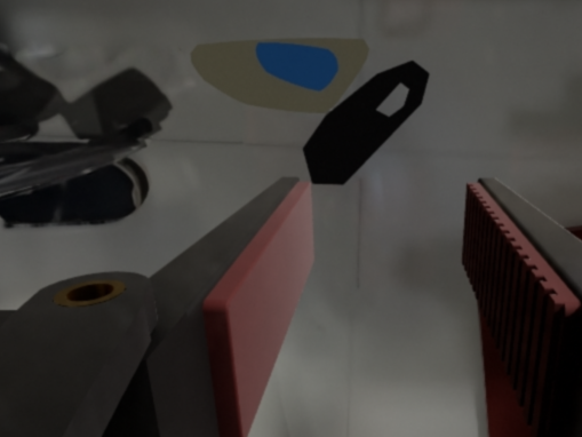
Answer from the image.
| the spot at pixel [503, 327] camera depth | 0.077 metres |
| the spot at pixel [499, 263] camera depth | 0.082 metres |
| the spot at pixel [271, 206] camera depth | 0.099 metres |
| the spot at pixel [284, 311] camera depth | 0.092 metres |
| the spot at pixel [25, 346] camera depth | 0.042 metres |
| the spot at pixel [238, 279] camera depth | 0.066 metres |
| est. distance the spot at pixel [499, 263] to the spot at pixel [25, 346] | 0.070 metres |
